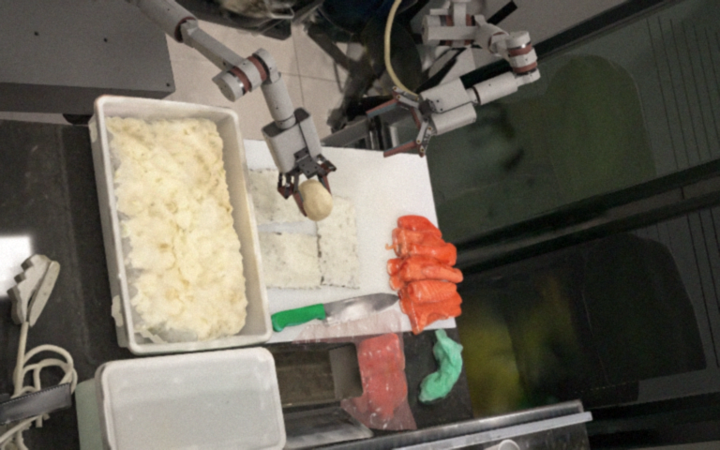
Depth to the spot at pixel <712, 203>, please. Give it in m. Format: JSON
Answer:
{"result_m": 2.40}
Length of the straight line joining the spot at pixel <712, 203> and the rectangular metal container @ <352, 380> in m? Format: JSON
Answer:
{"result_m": 0.97}
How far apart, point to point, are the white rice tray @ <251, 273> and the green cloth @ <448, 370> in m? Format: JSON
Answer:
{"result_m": 0.54}
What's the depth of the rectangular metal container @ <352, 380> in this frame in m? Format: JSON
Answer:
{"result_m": 2.00}
